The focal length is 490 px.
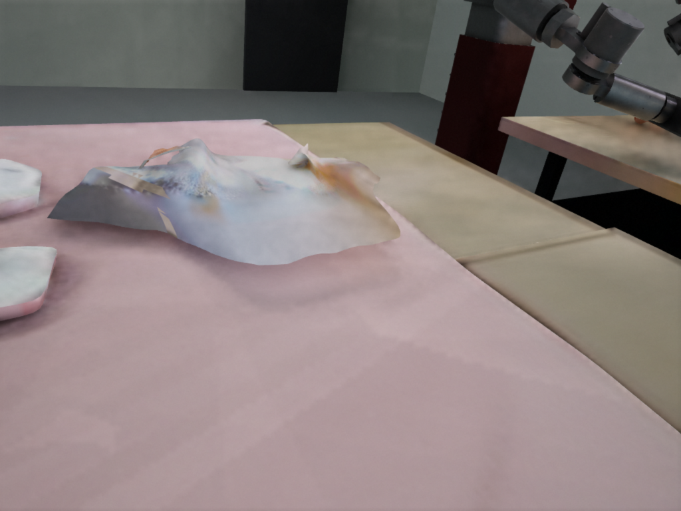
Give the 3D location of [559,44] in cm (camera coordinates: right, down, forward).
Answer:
(31.5, -30.4, 70.5)

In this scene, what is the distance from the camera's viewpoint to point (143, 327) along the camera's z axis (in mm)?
279

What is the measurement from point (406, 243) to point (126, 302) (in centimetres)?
22.2

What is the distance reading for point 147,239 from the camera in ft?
1.201

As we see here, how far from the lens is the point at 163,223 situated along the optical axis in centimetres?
36.6

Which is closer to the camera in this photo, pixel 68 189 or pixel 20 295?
pixel 20 295

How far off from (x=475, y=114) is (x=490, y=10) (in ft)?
0.754

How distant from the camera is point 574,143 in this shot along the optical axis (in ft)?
2.584

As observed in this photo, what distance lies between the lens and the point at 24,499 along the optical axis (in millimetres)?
185

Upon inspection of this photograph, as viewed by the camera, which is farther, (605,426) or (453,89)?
(453,89)

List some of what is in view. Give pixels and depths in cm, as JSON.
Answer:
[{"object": "white cloth", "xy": [342, 204], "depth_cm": 41.5}]

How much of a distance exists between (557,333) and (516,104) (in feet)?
3.408

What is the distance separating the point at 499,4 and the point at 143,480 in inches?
30.35

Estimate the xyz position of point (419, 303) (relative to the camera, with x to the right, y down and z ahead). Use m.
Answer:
(0.054, 0.033, 0.336)

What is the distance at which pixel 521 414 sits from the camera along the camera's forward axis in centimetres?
25.6

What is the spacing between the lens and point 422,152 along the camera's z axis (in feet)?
2.213

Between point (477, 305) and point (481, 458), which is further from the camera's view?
point (477, 305)

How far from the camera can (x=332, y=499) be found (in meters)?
0.201
